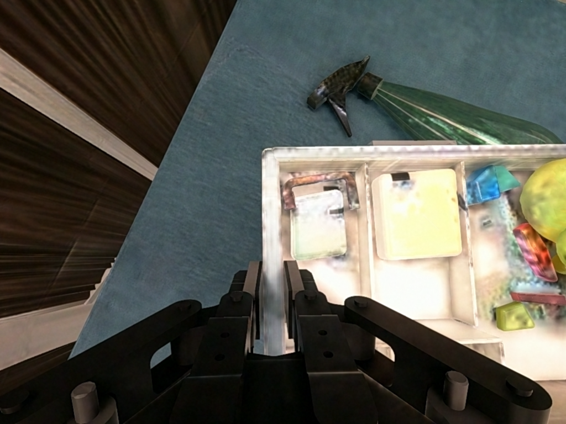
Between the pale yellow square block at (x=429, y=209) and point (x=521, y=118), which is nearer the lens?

The pale yellow square block at (x=429, y=209)

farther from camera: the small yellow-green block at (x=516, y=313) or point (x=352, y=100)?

Point (x=352, y=100)

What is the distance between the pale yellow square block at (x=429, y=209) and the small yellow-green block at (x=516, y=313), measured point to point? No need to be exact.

Around 3 in

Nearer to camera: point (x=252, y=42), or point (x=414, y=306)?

Point (x=414, y=306)

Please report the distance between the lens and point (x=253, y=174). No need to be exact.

Around 16 in

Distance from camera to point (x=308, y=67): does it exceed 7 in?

Yep

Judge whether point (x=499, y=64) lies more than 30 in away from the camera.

Nope

